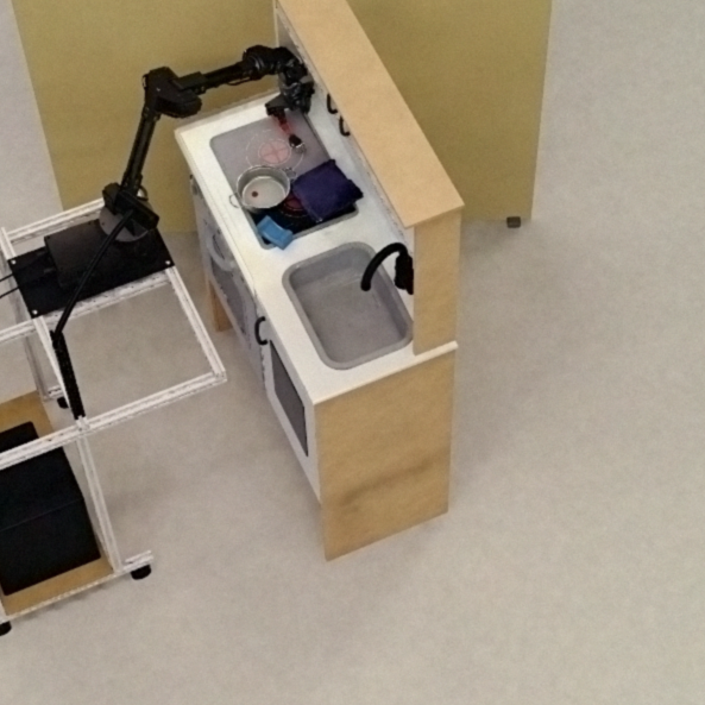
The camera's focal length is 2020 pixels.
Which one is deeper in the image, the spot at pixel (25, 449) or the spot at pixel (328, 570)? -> The spot at pixel (328, 570)
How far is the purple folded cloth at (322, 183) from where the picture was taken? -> About 3.76 metres
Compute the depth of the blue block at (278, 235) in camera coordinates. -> About 3.69 metres
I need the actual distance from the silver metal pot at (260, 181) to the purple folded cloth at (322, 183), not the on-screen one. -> About 0.12 metres
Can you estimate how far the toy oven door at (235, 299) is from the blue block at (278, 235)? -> About 0.31 metres
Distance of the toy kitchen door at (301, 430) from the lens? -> About 3.80 metres
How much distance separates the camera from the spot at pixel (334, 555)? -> About 4.12 metres
